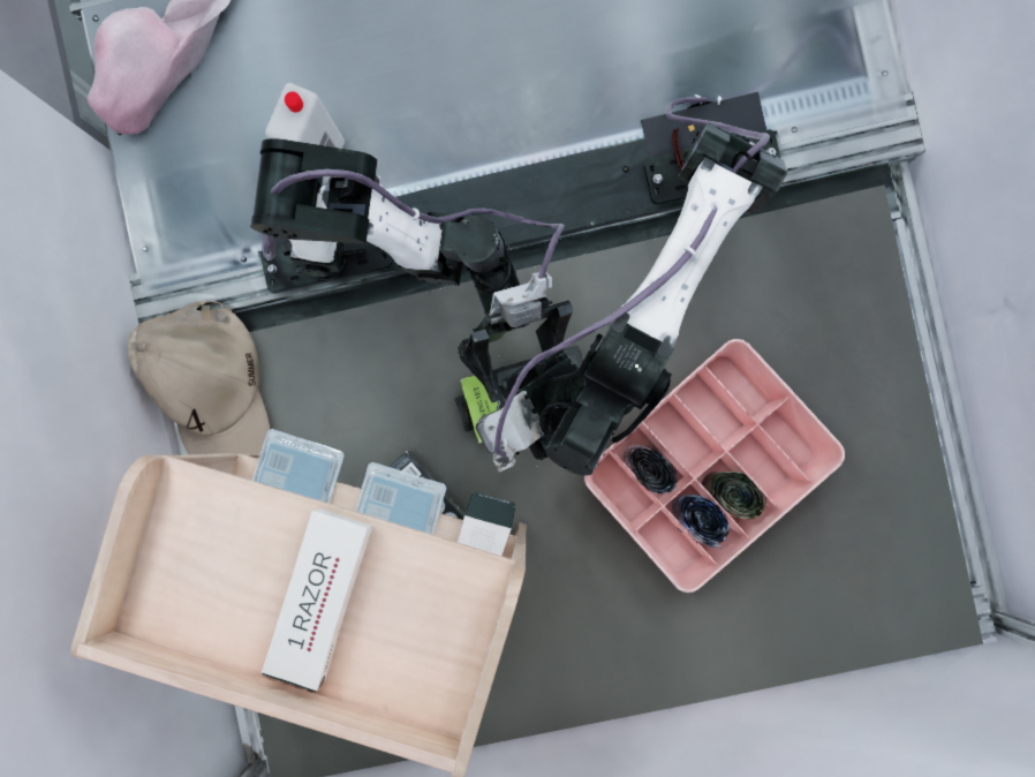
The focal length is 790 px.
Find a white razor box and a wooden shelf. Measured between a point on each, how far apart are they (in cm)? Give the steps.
White razor box: at (318, 618), depth ≈ 76.7 cm
Wooden shelf: at (216, 597), depth ≈ 80.8 cm
Offset in the image plane ≈ 11.4 cm
Depth offset = 80.8 - 76.7 = 4.1 cm
Straight-line distance = √(offset in the image plane² + depth offset²) = √(11.4² + 4.1²) = 12.1 cm
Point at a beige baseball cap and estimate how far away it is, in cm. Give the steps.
Pixel: (220, 357)
Edge pixels: (156, 405), (259, 363)
Apparent size = √((259 - 156)² + (405 - 363)²) = 111 px
Real size ≈ 16.2 cm
Depth = focal length · real size / apparent size = 790 · 16.2 / 111 = 115.3 cm
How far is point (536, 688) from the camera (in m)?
1.23
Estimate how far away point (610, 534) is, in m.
1.22
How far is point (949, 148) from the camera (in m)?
1.13
